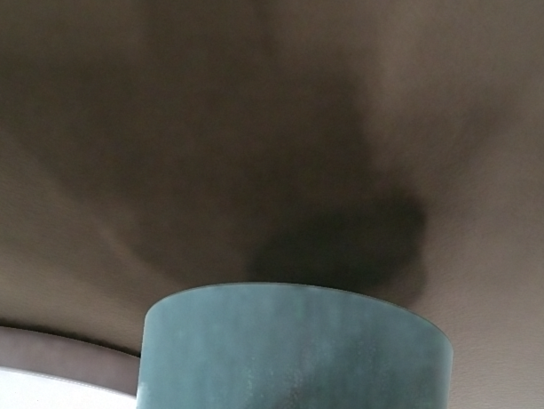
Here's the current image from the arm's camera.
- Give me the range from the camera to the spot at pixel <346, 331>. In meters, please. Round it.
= 0.12
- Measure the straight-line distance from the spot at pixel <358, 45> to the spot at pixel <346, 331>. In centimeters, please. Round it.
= 5
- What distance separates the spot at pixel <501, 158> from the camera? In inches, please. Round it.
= 5
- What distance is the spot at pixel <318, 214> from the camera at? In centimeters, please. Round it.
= 15
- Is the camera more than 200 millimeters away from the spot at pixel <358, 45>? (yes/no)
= no
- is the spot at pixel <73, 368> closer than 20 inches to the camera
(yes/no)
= yes
